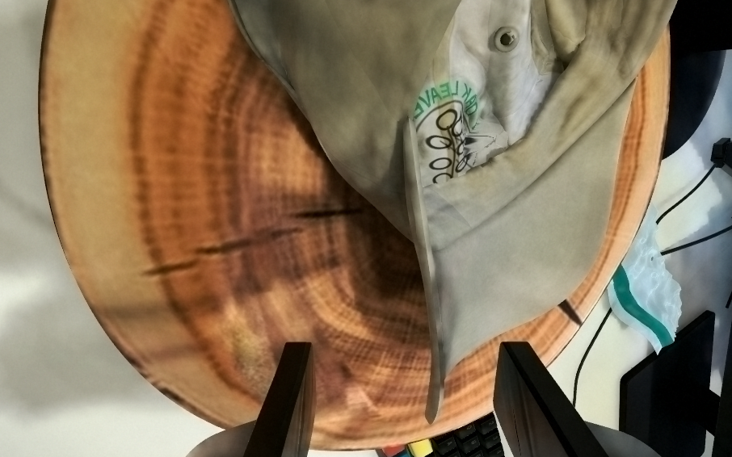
The distance between the camera and pixel [103, 17] comes out to 10.9 cm.
The distance from the camera to pixel [121, 80] is 11.4 cm.
Pixel [511, 347] is at a depth of 8.9 cm.
Of pixel [218, 210] and pixel [421, 333], the lower depth value goes to pixel [218, 210].
The distance from the camera to pixel [328, 280] is 15.9 cm.
From the viewpoint of this photo, pixel [479, 206] is 16.7 cm away.
